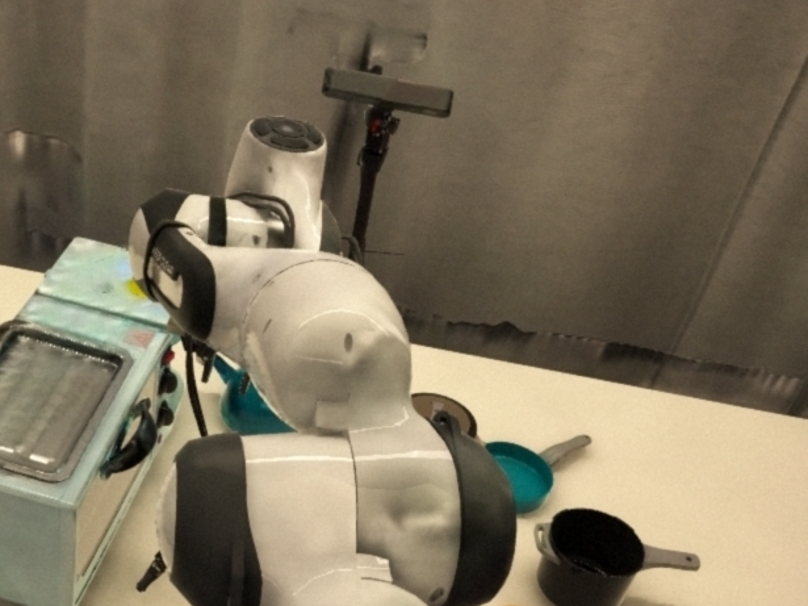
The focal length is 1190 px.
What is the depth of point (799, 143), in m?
1.775
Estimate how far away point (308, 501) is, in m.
0.670
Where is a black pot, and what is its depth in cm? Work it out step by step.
Position in the image: (603, 564)
Edge pixels: (587, 508), (627, 590)
Apparent size = √((627 - 587)² + (590 - 508)²) = 91 px
Real size ≈ 11.3 cm
Distance from the camera = focal length · real size / apparent size = 1190 · 11.3 / 91 = 147.8 cm
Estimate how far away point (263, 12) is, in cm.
172.4
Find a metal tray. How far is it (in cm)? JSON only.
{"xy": [45, 393], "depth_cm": 131.7}
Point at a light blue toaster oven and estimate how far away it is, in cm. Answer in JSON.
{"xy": [62, 550], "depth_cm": 123.3}
